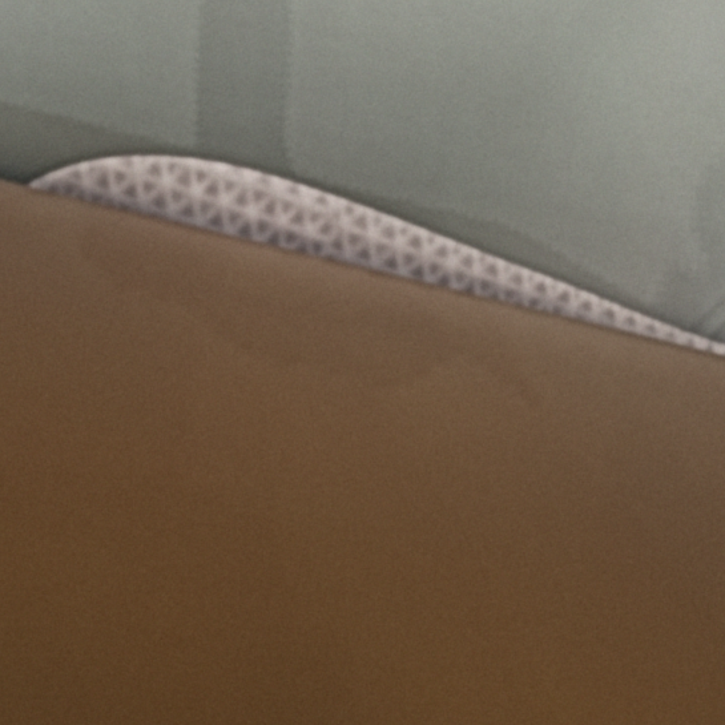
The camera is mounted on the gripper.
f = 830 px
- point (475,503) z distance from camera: 0.048 m
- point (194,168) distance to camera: 0.102 m
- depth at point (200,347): 0.061 m
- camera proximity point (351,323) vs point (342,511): Point (342,511)
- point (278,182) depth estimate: 0.104 m
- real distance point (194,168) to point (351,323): 0.037 m
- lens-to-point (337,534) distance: 0.041 m
